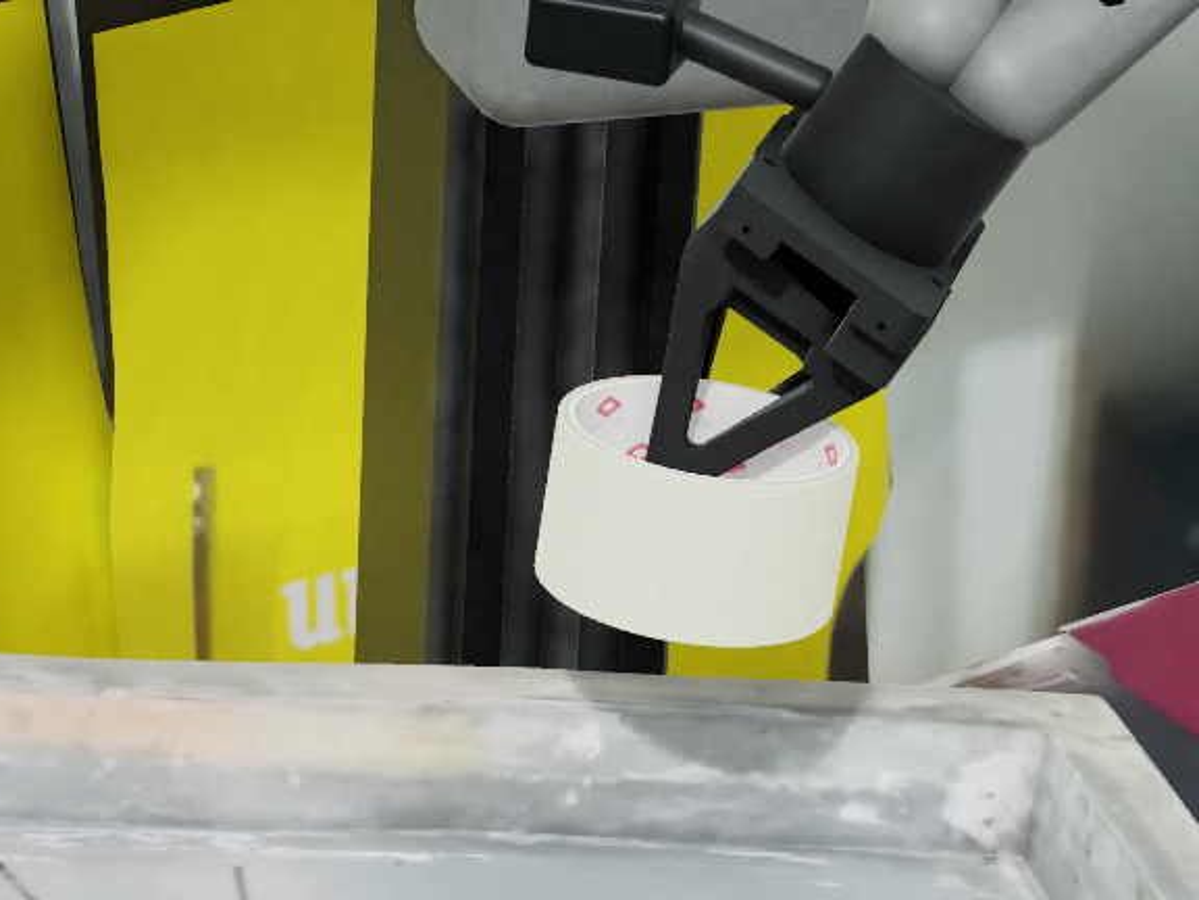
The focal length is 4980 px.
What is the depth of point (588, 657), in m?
1.96
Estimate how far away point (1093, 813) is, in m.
1.43
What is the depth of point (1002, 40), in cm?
135.9
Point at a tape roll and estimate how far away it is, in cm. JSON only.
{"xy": [706, 590], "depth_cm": 136.2}
